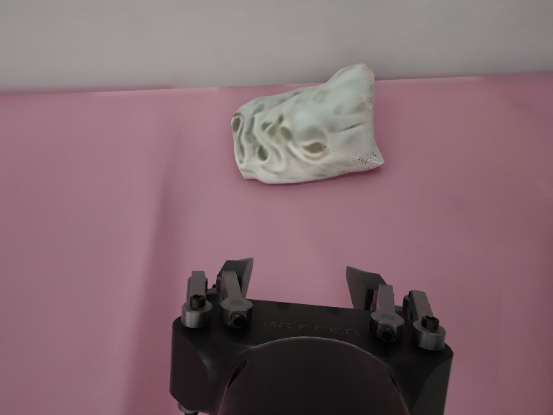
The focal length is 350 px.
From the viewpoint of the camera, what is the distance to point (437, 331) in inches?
4.44

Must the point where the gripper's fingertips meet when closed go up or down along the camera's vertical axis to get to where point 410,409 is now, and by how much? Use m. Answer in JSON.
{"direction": "down", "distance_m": 0.019}

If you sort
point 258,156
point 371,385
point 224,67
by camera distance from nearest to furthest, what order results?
point 371,385
point 258,156
point 224,67

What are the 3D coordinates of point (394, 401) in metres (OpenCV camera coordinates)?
(0.025, 0.041, 0.075)

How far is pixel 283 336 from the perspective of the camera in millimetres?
114

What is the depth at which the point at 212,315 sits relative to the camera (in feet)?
0.408

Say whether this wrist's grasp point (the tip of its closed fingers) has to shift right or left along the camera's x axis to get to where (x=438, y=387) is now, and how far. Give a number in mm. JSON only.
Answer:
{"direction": "right", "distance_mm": 35}

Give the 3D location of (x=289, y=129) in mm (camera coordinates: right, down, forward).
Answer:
(14, -84, 379)

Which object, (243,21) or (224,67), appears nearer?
(243,21)

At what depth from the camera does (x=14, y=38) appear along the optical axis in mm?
423

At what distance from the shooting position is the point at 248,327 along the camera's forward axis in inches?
4.65

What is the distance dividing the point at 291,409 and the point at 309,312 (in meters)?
0.070

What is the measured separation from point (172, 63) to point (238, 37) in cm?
9.5

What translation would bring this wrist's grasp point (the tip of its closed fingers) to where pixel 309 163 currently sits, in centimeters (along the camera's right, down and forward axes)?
(2.0, -8.4, 13.2)

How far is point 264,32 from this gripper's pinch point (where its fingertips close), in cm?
32.7

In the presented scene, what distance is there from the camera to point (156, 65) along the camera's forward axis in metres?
0.463

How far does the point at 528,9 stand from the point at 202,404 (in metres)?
0.556

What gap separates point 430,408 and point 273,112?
0.338 metres

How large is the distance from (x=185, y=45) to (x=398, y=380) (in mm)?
453

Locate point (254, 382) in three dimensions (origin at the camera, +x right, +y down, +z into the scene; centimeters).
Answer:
(-0.5, 3.9, 7.8)

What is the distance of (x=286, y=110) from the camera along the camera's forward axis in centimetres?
39.4

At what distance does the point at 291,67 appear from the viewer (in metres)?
0.477

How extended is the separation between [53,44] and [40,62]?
3.6 cm

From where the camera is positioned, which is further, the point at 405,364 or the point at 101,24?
the point at 101,24

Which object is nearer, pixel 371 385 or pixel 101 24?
pixel 371 385

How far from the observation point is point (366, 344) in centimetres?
11.4

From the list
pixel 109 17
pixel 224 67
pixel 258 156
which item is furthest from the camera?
pixel 224 67
